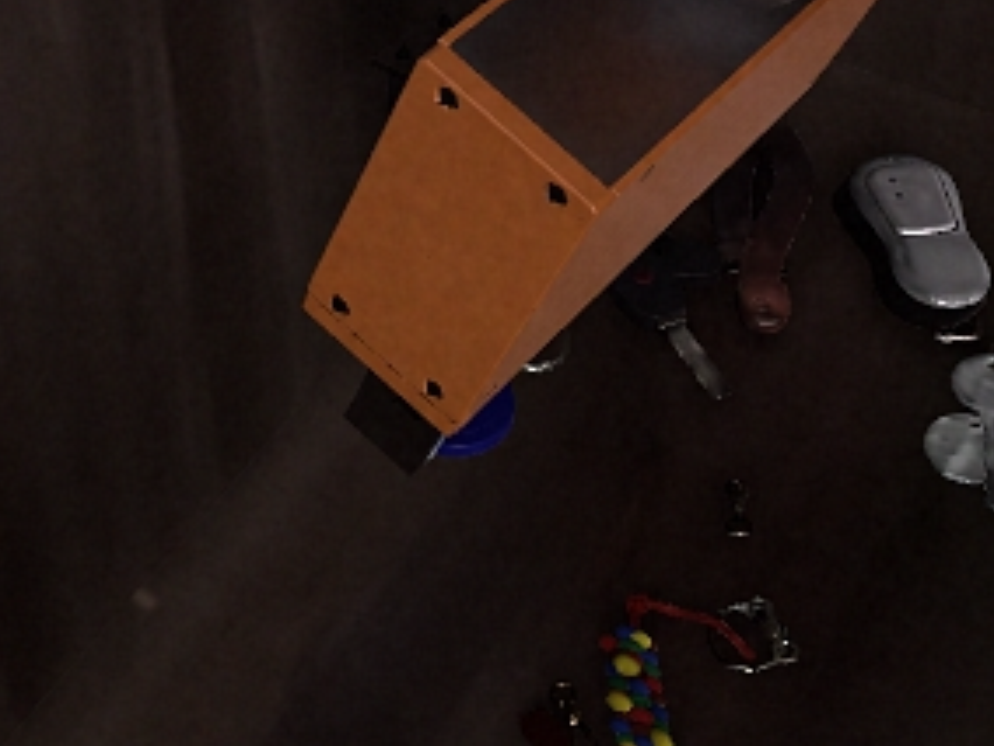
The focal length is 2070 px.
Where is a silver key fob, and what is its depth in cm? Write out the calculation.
Pixel: (936, 285)
Edges: (871, 277), (965, 226)
Size in pixels = √((965 − 871)² + (277 − 226)²) = 107 px
True size ≈ 4.1 cm
Distance = focal length × true size / size in pixels = 2070 × 4.1 / 107 = 79.3 cm
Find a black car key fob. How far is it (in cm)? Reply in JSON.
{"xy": [645, 285], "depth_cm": 76.5}
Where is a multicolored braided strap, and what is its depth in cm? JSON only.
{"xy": [631, 663], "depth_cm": 64.3}
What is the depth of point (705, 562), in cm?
68.8
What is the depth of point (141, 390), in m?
0.623
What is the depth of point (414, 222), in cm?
40.3
